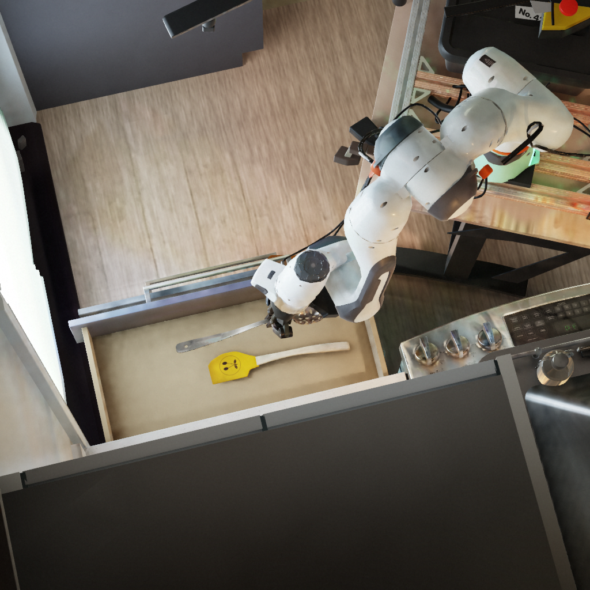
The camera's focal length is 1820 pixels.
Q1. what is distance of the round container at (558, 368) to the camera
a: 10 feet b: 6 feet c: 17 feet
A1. a: 10 feet

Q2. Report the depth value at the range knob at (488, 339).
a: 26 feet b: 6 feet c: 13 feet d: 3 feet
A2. c: 13 feet

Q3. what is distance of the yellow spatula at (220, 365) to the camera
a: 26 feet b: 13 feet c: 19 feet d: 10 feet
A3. b: 13 feet

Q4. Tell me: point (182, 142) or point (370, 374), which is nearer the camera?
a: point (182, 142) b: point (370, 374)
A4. b: point (370, 374)

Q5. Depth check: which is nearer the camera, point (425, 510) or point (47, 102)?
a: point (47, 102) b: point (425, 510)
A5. b: point (425, 510)

